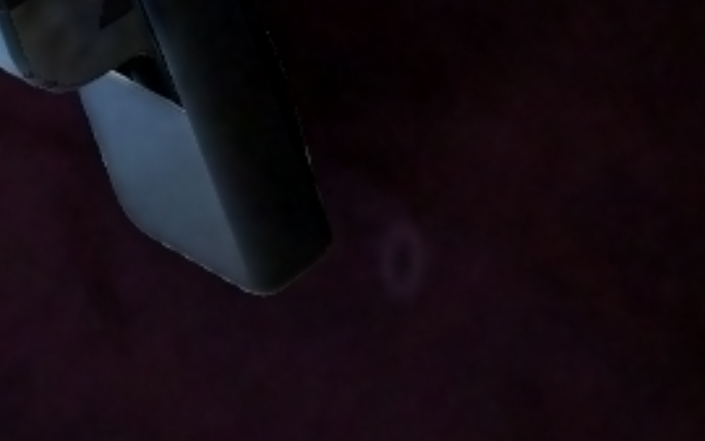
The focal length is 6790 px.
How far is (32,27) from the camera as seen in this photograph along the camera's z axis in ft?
1.762

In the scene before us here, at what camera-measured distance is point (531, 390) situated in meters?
0.569

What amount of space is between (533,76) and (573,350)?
0.023 m

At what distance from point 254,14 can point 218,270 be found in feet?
0.087

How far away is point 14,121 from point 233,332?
2.7cm

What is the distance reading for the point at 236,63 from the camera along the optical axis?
54.7 centimetres

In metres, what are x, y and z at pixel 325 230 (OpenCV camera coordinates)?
(-0.002, 0.001, 0.559)

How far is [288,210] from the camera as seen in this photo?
21.88 inches

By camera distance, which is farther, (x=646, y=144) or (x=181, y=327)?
(x=181, y=327)

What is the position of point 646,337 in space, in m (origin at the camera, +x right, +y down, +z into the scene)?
(0.024, 0.010, 0.559)

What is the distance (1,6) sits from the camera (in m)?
0.535

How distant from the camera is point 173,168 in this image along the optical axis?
558mm

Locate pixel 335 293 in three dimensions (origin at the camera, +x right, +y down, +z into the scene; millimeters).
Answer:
(-1, 6, 582)

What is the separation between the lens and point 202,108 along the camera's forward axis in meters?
0.547

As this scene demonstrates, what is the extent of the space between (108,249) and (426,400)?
0.122ft

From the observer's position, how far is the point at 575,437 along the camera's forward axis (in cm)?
56.7

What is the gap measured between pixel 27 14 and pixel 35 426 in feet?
0.281

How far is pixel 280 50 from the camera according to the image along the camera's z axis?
57.6 cm
